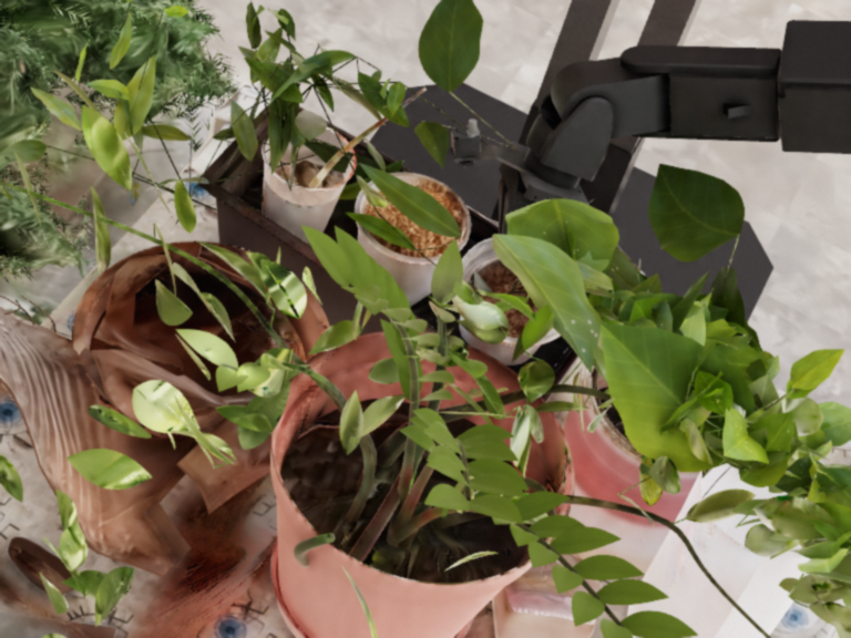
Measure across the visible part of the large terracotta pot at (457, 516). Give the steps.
True span ≈ 28.9 cm
Edge pixels: (277, 512), (602, 392)
Span in pixels = √((602 - 277)² + (512 - 392)²) = 346 px
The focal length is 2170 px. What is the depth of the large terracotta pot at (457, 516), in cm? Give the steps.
Distance = focal length · true span / span in pixels = 2170 · 28.9 / 346 = 181.3 cm
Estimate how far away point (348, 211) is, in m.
2.228
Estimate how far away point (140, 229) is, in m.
2.240
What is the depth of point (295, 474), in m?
1.897
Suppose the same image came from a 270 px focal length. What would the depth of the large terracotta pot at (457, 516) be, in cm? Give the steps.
Distance = focal length · true span / span in pixels = 270 · 28.9 / 346 = 22.6 cm
